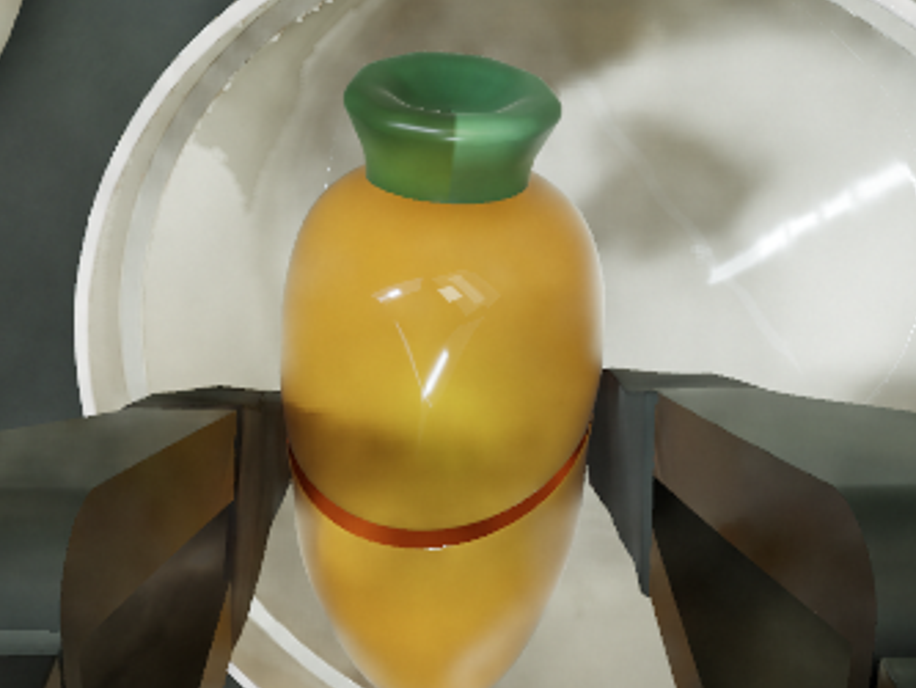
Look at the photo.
grip width for the toy carrot at 466,257:
3.4 cm.
the toy carrot at 466,257 measured length:
5.0 cm.
